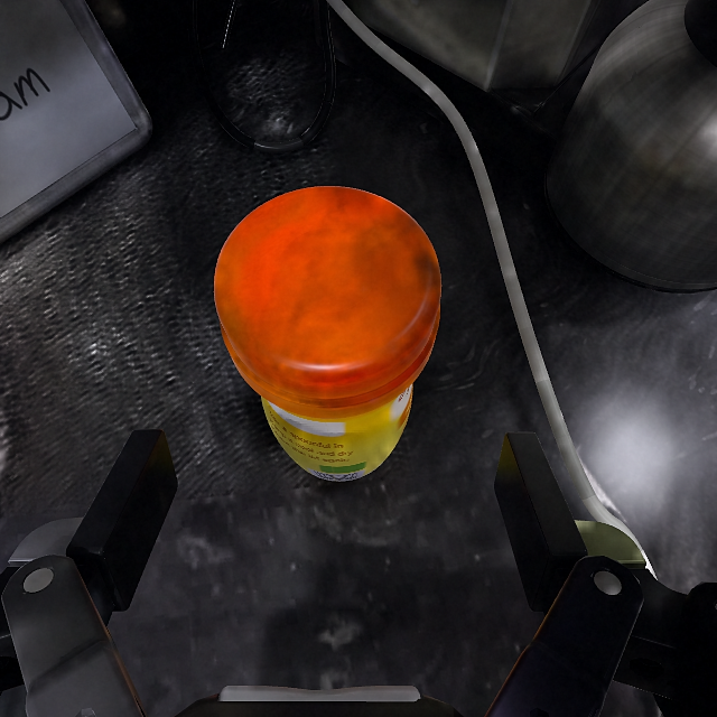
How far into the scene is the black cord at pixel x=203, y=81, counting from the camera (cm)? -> approximately 42.1cm
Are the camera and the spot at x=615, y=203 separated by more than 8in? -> yes
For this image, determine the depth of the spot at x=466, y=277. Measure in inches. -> approximately 14.0in
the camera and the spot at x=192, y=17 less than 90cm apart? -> yes
